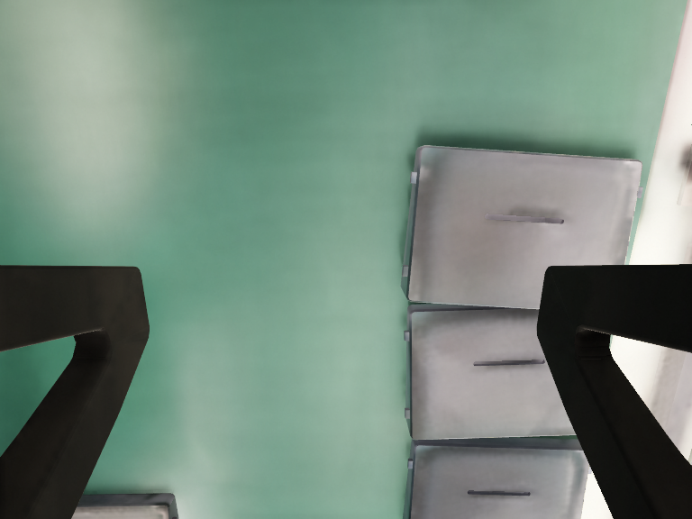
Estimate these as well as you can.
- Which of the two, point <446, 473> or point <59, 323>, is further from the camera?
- point <446, 473>
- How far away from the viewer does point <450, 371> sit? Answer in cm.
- 19.1 centimetres
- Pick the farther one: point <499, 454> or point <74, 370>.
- point <499, 454>
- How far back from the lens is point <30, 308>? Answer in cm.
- 5.9 centimetres
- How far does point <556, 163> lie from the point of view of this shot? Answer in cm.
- 16.6 centimetres
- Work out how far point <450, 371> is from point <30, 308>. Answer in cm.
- 15.9 centimetres
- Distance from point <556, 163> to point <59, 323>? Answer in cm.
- 15.6 centimetres
